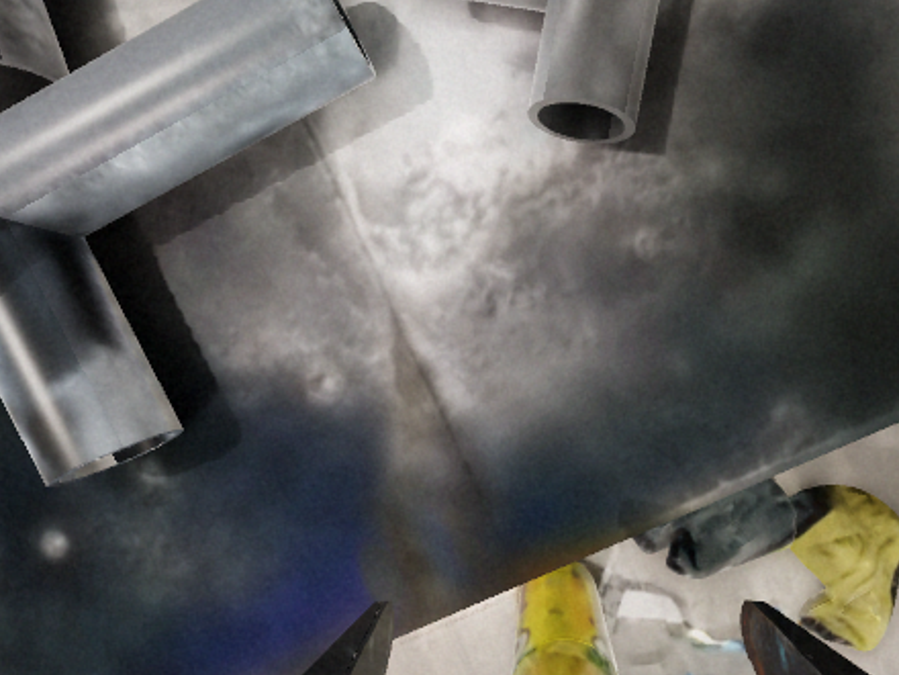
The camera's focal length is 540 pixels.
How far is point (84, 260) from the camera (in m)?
0.14
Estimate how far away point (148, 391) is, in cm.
14.5
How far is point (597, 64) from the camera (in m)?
0.12
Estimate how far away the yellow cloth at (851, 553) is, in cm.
42.4
